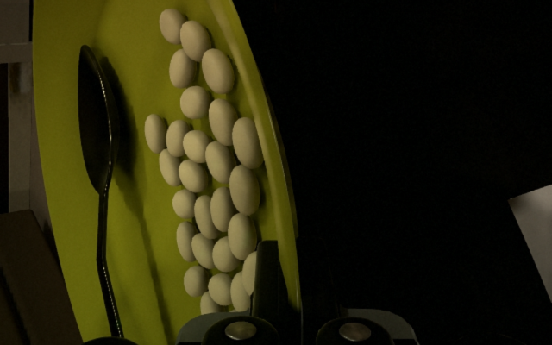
- From where the camera sits, does the spot at pixel <551, 227> lie nearer than the spot at pixel <411, 167>?
- yes
- From where the camera sits, does the spot at pixel <327, 298> lie nearer than the spot at pixel <435, 31>?
- yes
- From where the camera sits, does the spot at pixel <492, 126> lie nearer than the spot at pixel <88, 239>?
- yes
